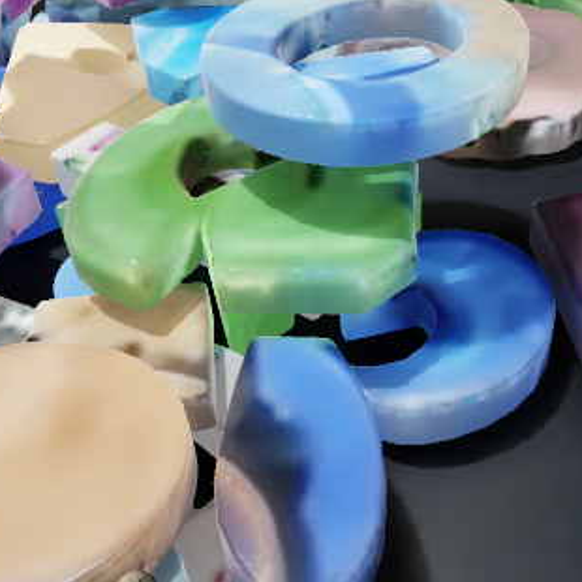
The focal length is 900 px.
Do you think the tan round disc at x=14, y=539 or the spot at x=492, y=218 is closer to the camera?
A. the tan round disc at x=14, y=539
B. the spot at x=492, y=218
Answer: A
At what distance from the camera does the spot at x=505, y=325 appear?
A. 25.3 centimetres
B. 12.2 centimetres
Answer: B
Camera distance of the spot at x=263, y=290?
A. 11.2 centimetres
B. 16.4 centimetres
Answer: A
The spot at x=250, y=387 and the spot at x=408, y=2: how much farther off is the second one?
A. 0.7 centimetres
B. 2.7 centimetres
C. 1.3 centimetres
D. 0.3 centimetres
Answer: B
